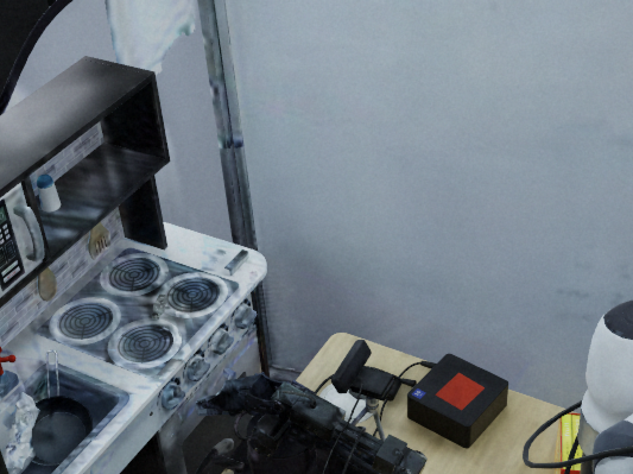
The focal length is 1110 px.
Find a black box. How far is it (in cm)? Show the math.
Location: (453, 398)
Edges: (420, 380), (494, 419)
Span in pixels = sqrt((494 - 420)^2 + (419 - 380)^2) = 84 px
Real span ≈ 12.4 cm
Depth = focal length * real span / span in pixels = 1110 * 12.4 / 84 = 163.9 cm
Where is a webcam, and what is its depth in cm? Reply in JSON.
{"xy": [369, 379], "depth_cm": 158.6}
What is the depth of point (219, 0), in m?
2.094
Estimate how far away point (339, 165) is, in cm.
222.3
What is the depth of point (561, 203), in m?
2.072
